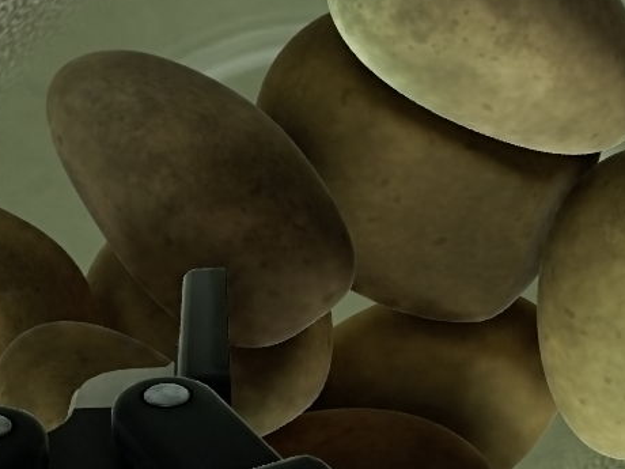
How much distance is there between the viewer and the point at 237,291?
234 millimetres

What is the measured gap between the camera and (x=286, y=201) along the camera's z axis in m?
0.234

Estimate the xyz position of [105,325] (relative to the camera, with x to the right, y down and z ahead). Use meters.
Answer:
(-0.051, 0.023, 0.269)

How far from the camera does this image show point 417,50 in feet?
0.752

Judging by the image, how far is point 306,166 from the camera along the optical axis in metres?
0.242

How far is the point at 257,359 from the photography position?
10.27 inches

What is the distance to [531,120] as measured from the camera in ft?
0.795

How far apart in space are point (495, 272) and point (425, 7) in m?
0.084

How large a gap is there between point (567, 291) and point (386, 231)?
0.157 feet

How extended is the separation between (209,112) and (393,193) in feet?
0.175

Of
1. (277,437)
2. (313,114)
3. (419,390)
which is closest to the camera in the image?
(313,114)

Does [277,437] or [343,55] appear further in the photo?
[277,437]

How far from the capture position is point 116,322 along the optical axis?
0.871 ft

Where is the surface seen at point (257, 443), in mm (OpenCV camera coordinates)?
(-6, 21, 108)

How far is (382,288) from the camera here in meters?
0.288

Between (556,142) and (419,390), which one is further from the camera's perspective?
(419,390)

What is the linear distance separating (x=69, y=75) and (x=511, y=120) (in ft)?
0.323

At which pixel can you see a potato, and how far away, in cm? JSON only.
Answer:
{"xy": [193, 147], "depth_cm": 23.2}
